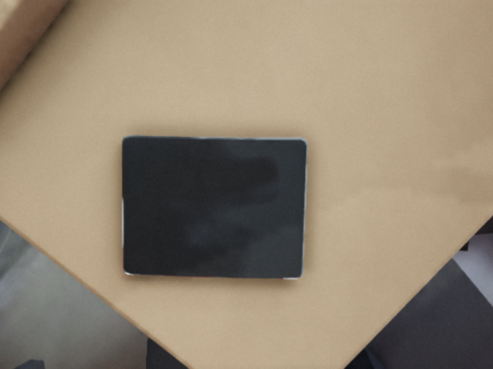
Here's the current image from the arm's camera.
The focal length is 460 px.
> What translation, sideways and vertical only, points the jaws at the black rectangular slab?
25 mm to the left, 0 mm up.
> Fingertips: closer than 180 mm to the spot at pixel 289,147?
Yes.
> What's the lateral misalignment of the spot at pixel 365,309 relative to the jaws?
48 mm to the right.
> Is the black rectangular slab still farther away than 40 mm along the line the tool tip is pointing?
Yes.
> Robot, how far are your fingertips from the spot at pixel 329,242?
91 mm.
